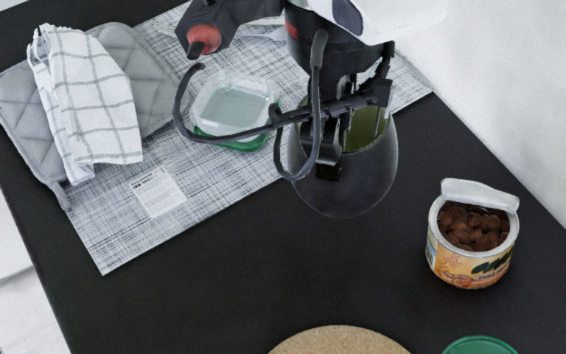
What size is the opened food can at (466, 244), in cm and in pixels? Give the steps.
Physical size ≈ 10.7 cm
Edge pixels: (455, 287), (484, 184)
Size in the image = sqrt((484 - 455)^2 + (287 - 184)^2) = 107 px
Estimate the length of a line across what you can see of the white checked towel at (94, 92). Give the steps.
Physical size ≈ 10.8 cm
Edge pixels: (45, 109), (129, 81)
Size in the image = sqrt((129 - 45)^2 + (109 - 81)^2) = 89 px
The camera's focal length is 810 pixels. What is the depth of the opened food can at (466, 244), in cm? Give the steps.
Distance from the camera = focal length * physical size / size in the image = 810 * 10.7 / 107 = 81.0 cm
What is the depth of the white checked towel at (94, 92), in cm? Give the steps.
Distance from the camera = focal length * physical size / size in the image = 810 * 10.8 / 89 = 98.3 cm
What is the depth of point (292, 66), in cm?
102.1
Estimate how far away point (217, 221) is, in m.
0.89
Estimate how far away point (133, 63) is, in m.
1.03
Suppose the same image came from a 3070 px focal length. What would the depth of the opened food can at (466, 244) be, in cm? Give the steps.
Distance from the camera = focal length * physical size / size in the image = 3070 * 10.7 / 107 = 307.0 cm
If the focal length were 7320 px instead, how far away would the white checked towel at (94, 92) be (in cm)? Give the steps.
Distance from the camera = focal length * physical size / size in the image = 7320 * 10.8 / 89 = 888.3 cm
